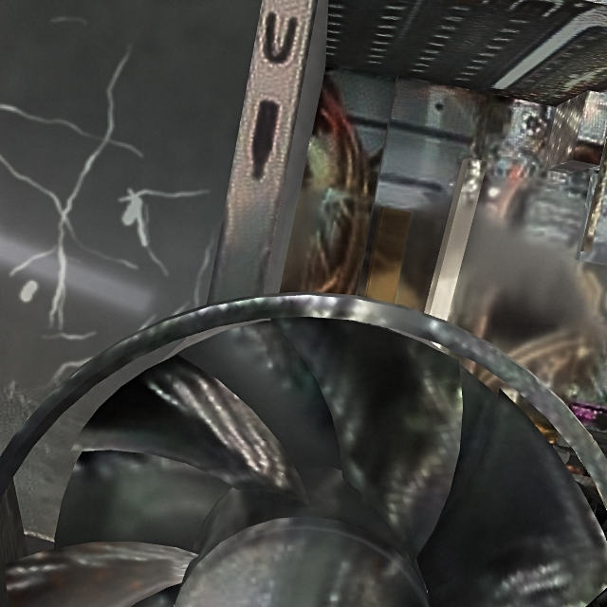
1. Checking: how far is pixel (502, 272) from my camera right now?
355 mm.
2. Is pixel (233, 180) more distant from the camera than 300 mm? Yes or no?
No.
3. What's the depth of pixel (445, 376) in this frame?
103 mm.
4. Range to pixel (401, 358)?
106 mm.
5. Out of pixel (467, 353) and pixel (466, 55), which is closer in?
Pixel (467, 353).
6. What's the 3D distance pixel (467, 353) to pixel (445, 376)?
7 mm.
